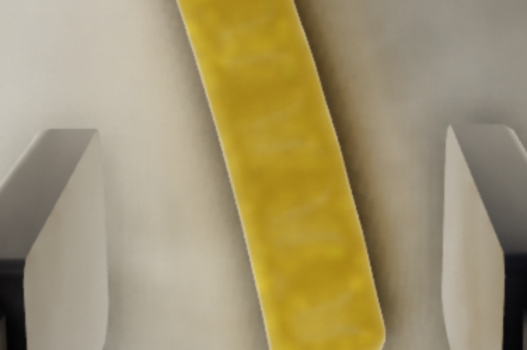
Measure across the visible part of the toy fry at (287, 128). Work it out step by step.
True span ≈ 1.2 cm
Edges: (221, 147), (330, 117)
Span in pixels = √((330 - 221)² + (147 - 117)²) = 113 px
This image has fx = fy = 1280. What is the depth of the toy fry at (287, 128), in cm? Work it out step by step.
Distance = focal length · true span / span in pixels = 1280 · 1.2 / 113 = 13.6 cm
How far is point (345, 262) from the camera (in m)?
0.13
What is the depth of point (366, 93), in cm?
14.5
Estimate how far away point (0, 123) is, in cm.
14.5
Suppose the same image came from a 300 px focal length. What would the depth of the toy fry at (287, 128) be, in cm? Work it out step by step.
Distance = focal length · true span / span in pixels = 300 · 1.2 / 113 = 3.2 cm
